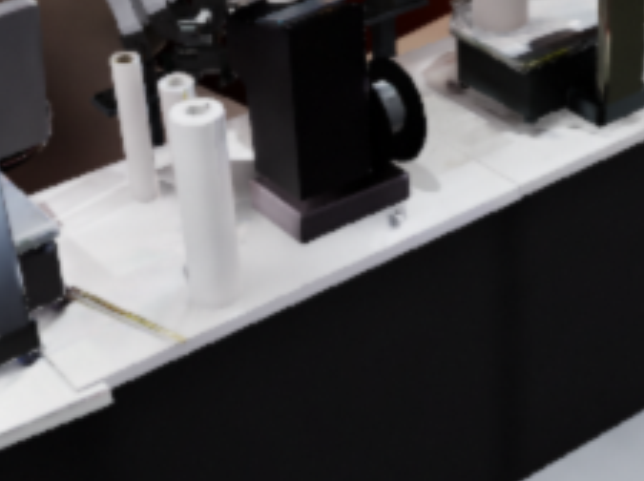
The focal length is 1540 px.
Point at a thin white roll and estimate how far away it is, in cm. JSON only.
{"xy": [141, 173], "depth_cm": 288.7}
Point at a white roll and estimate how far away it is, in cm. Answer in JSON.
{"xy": [190, 130], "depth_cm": 244.5}
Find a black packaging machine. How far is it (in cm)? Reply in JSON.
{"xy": [316, 101], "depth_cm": 268.0}
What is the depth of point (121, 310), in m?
2.612
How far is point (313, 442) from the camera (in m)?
2.906
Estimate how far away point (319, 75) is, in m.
2.661
